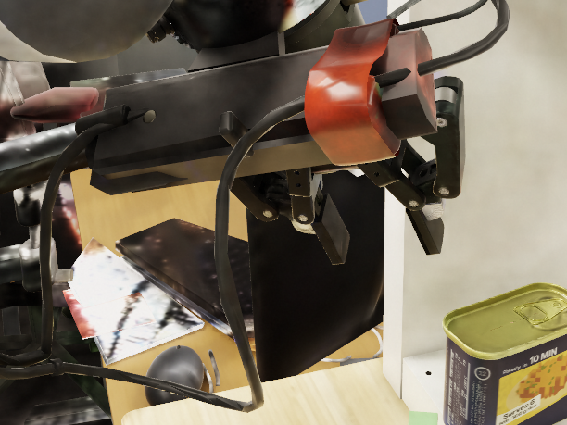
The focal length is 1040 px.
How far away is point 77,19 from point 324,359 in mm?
1063

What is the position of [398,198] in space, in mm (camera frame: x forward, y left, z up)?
(529, -59, 7)

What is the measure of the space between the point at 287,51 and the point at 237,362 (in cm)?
96.9

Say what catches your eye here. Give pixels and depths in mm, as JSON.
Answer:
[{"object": "papers", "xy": [103, 267], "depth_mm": 1592}, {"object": "meat can", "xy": [535, 329], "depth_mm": 678}]

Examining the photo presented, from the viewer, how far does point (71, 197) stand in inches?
90.52

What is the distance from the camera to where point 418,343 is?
786 mm

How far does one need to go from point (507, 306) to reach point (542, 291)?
0.111 feet

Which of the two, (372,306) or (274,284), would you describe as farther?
(372,306)

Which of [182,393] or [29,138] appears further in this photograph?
[29,138]

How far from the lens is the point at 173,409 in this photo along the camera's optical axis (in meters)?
0.806

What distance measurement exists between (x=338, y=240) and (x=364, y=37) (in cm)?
20.5

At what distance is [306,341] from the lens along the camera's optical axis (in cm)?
106.9

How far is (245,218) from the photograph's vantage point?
173.5cm

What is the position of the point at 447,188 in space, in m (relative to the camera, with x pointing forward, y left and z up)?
(0.517, -0.081, 0.012)

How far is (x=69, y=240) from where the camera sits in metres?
2.134

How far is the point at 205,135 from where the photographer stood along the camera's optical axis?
40.4cm

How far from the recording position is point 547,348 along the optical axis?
67.4 cm

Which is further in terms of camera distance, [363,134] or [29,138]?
[29,138]
